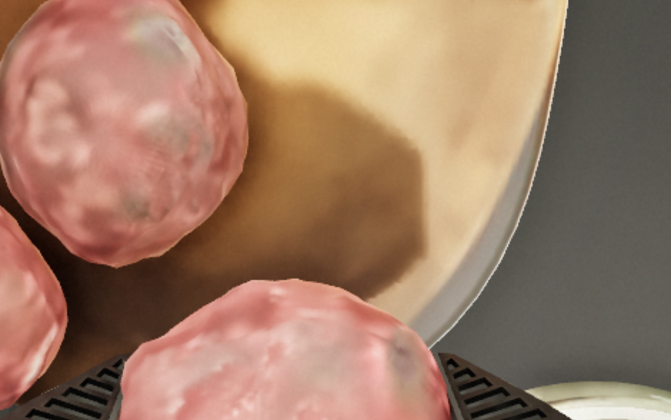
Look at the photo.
Question: What depth would a depth sensor at the camera report for the meatball at column 290, row 402?
Answer: 149 millimeters

Question: what is distance of point column 541, row 39 to the camera
Answer: 232 millimeters

Question: Tell me how far into the scene point column 53, row 147 sits, measured from the camera.
Answer: 191 millimeters

Question: How far are the meatball at column 290, row 402 and point column 389, row 390 from each other?
Answer: 17 millimeters

Question: which of point column 439, row 413 and point column 100, row 310 does the camera see from farther away
Answer: point column 100, row 310

Question: closest to cam between point column 147, row 403 and point column 160, row 33?
Answer: point column 147, row 403

